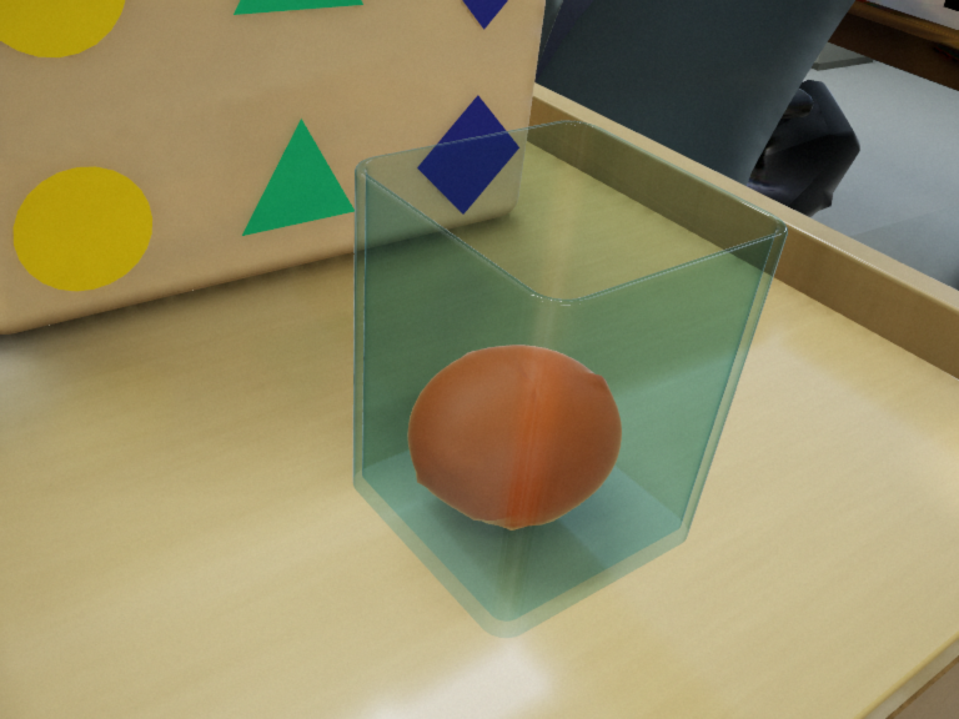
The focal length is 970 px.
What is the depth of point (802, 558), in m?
0.213
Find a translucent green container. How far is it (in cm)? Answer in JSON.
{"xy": [565, 348], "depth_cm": 14.7}
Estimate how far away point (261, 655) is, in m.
0.178
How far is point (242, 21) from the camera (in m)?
0.241
